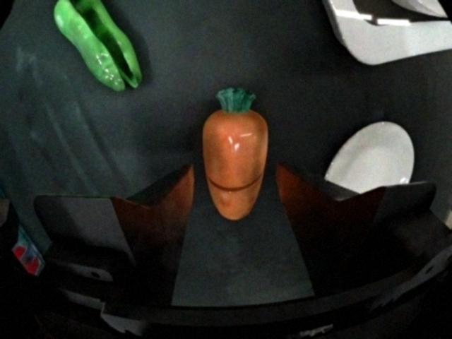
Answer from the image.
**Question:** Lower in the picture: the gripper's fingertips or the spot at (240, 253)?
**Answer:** the spot at (240, 253)

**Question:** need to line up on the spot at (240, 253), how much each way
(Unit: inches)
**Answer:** right by 0.3 inches / down by 3.7 inches

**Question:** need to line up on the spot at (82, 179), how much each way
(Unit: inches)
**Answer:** left by 4.7 inches / down by 0.7 inches

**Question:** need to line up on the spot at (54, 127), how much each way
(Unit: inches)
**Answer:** left by 5.4 inches / up by 1.1 inches

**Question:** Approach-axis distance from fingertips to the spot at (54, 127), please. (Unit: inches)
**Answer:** 1.0 inches

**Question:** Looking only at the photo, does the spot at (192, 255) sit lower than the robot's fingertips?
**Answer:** yes

